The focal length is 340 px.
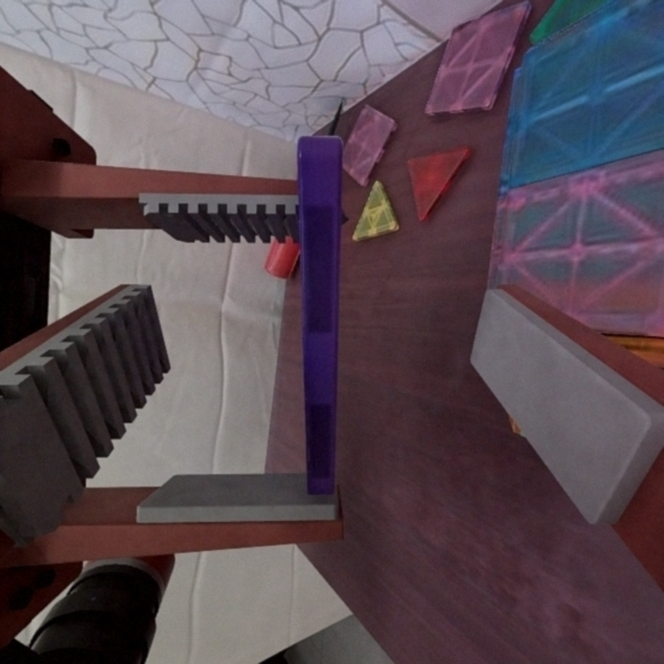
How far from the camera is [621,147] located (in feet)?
0.488

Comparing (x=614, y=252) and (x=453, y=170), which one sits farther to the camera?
(x=453, y=170)

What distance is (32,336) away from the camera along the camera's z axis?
49 millimetres

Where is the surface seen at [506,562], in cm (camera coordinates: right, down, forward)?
(12.8, 16.8, 24.9)

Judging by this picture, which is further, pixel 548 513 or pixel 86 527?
pixel 548 513

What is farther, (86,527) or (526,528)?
(526,528)

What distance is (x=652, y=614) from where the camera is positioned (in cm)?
18.6

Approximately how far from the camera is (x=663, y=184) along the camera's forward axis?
0.137 m

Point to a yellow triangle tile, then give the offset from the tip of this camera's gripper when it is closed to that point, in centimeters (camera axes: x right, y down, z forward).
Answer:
(366, 228), offset (4.3, -11.9, 32.4)

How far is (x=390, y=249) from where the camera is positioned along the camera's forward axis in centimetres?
37.3

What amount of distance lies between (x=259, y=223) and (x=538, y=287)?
153 millimetres

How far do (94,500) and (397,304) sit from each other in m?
0.313

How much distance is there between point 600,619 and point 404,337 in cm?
23.6

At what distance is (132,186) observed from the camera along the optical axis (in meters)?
0.071

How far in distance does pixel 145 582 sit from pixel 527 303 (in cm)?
30.3

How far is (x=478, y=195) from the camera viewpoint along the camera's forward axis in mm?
292

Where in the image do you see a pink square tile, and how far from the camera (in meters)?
(463,85), 0.306 meters

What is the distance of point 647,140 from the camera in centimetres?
14.2

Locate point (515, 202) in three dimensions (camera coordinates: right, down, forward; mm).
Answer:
(99, -70, 185)

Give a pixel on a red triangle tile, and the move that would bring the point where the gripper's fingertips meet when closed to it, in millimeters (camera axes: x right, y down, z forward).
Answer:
(431,182), offset (97, -142, 252)
